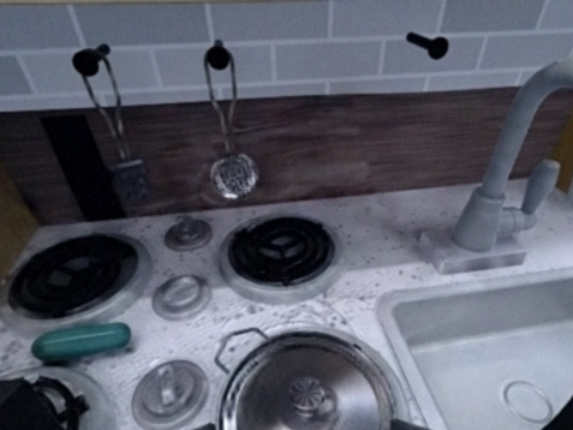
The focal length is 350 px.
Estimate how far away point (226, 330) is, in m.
0.299
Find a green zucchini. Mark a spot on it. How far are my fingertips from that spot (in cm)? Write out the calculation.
Where the fingertips would meet: at (303, 429), depth: about 14.8 cm
Green zucchini: at (66, 350), depth: about 26.5 cm
Forward = object depth - fingertip depth = 26.5 - 14.8 = 11.7 cm
Right of the fingertips: about -17.8 cm
Down from the fingertips: about 0.3 cm
Total distance = sqrt(forward^2 + right^2 + down^2) = sqrt(11.7^2 + (-17.8)^2 + 0.3^2) = 21.3 cm
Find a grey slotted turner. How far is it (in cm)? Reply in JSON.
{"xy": [130, 165], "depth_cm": 34.7}
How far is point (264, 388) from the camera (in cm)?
20.7
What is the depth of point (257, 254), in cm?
35.2
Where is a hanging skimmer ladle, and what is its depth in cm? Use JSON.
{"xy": [250, 166], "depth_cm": 35.7}
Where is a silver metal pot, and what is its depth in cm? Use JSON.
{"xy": [392, 408], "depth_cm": 19.6}
